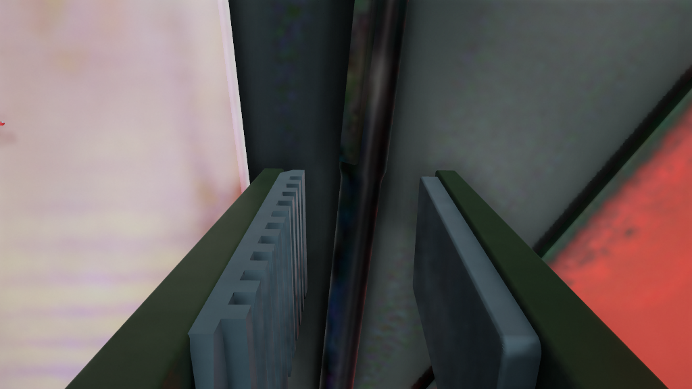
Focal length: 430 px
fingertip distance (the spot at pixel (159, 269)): 4.3 centimeters
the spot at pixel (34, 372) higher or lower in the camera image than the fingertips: lower
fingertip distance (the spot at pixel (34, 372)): 8.4 centimeters
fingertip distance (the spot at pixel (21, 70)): 6.7 centimeters
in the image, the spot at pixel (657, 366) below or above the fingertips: below
